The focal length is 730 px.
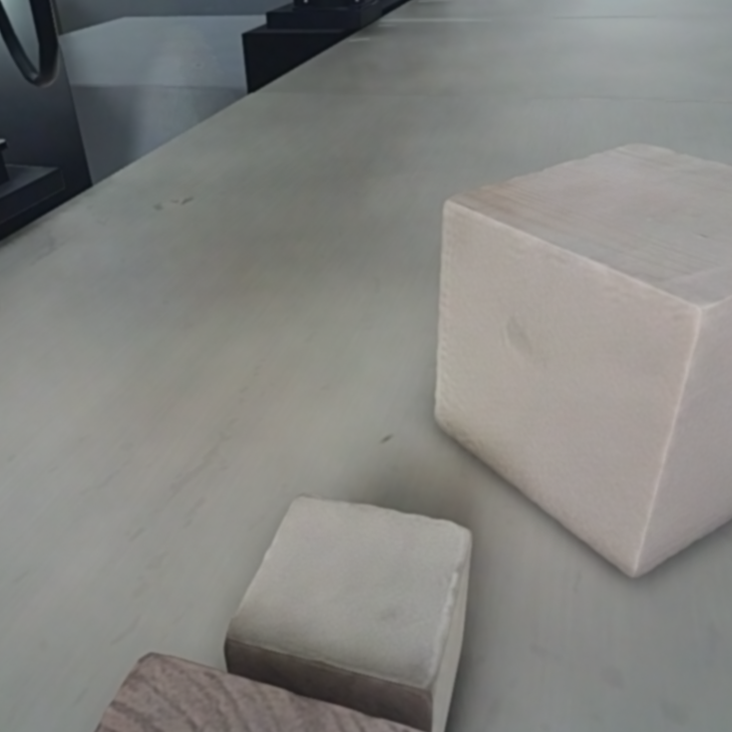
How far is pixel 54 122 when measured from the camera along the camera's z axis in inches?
29.08

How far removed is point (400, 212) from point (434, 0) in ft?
3.11

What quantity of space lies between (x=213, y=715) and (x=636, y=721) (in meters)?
0.10

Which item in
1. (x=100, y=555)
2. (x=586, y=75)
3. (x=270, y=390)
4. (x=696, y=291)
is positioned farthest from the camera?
(x=586, y=75)

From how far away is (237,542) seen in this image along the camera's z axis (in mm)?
204

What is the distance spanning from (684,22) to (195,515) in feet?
3.05

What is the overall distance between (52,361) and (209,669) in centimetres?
20.8

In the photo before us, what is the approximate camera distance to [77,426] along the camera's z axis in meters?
0.25

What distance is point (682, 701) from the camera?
0.16 metres

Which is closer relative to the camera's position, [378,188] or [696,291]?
[696,291]

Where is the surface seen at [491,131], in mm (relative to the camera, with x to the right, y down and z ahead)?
(91, -172, 543)

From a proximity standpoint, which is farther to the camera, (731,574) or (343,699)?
(731,574)

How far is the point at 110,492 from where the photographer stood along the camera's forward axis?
8.73 inches

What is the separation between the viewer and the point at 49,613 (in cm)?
18.3

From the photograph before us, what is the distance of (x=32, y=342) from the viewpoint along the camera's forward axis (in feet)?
0.98

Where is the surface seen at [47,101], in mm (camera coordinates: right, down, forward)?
(-367, -305, 823)

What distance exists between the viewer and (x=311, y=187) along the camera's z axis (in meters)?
0.45
